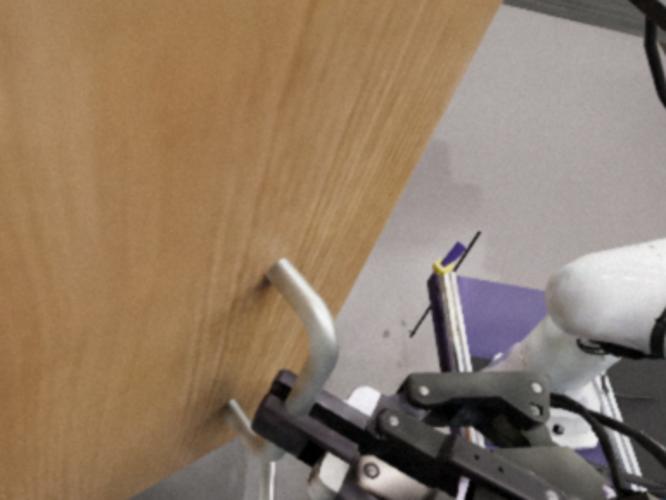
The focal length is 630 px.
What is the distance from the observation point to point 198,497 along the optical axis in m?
0.78

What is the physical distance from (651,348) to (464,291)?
0.49 m

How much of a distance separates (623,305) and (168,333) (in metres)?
0.73

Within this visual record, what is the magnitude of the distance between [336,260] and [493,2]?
3.84 inches

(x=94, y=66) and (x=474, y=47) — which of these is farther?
(x=474, y=47)

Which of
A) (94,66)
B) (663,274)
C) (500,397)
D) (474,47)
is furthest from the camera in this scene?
(663,274)

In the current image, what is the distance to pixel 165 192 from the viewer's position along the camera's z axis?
13.9cm

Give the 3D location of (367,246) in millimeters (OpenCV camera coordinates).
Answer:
(12, -1, 242)

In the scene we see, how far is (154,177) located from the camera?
13.3cm

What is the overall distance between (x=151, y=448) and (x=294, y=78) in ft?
0.58

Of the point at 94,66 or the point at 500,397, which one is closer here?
the point at 94,66

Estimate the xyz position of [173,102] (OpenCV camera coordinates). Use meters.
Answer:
(-0.032, -0.029, 0.121)

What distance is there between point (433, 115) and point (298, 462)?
1.71m

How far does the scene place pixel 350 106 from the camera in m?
0.17

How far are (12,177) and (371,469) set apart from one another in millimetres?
155

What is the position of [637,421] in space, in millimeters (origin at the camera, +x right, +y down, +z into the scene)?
(552, 319, 1243)

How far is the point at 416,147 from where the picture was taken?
20.7 centimetres

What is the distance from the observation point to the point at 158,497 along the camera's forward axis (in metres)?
0.77

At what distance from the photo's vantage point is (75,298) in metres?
0.14

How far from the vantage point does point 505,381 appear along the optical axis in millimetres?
255

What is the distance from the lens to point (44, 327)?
14.4 cm

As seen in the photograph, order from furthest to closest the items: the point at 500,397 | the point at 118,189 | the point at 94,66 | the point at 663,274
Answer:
the point at 663,274, the point at 500,397, the point at 118,189, the point at 94,66
